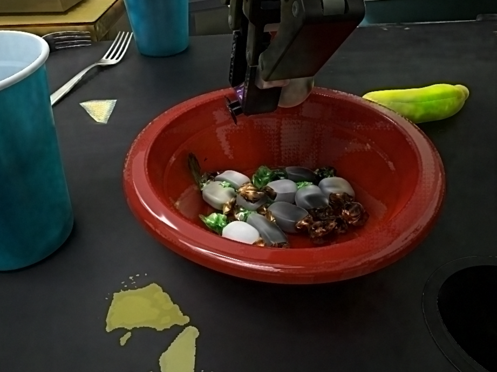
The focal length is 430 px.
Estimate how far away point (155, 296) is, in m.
0.232
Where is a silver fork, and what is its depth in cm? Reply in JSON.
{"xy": [69, 85], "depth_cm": 44.8}
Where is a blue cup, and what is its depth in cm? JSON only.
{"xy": [152, 13], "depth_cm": 47.6}
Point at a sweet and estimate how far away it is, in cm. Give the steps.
Position in the image: (224, 201)
Edge pixels: (188, 167), (243, 216)
Apparent span = √((243 − 188)² + (216 − 167)²) = 74 px
Physical span ≈ 4.7 cm
Depth = focal length × physical span ÷ apparent span = 430 × 4.7 ÷ 74 = 27.3 cm
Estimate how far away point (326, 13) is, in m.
0.165
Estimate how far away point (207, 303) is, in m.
0.227
